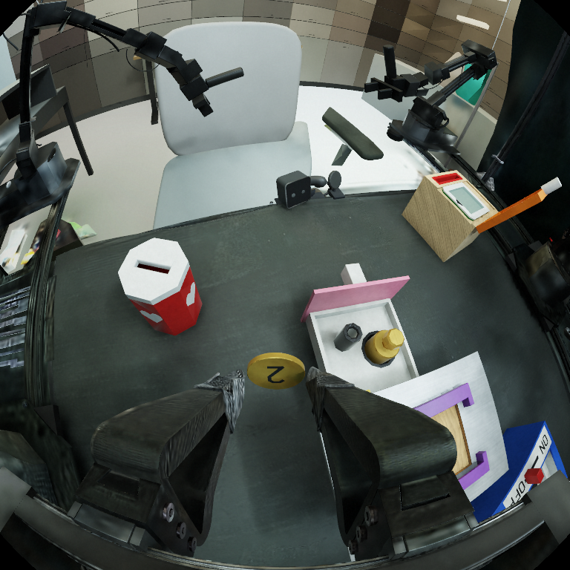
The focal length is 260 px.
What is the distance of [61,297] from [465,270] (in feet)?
2.087

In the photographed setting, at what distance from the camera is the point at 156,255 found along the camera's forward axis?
0.218m

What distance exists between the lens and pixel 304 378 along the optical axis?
26.4 cm

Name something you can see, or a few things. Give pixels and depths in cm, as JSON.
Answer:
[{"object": "charity tin", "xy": [160, 288], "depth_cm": 20.2}, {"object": "dark grey hollow cylinder", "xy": [351, 332], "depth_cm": 23.8}, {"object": "pane", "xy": [456, 191], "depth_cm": 33.9}, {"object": "gold coin", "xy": [270, 372], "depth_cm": 11.8}, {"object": "weight", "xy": [379, 345], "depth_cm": 23.5}]

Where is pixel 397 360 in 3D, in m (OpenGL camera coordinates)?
(0.118, -0.079, -0.248)

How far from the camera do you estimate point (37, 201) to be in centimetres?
31.5

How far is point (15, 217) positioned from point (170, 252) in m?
0.424

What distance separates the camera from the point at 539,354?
0.312 meters

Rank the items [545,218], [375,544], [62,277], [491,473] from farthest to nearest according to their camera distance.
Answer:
[545,218]
[62,277]
[491,473]
[375,544]

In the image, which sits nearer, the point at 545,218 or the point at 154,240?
the point at 154,240

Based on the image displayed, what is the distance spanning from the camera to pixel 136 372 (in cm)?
24.1

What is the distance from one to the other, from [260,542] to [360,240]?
0.407 meters

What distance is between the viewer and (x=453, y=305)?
339mm

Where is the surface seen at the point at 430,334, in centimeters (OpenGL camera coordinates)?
(19.5, -6.6, -30.9)

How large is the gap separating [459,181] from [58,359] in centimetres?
66.4

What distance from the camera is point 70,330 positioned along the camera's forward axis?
247 mm

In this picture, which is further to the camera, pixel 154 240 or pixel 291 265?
pixel 291 265

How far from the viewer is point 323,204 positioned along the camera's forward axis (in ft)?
1.336
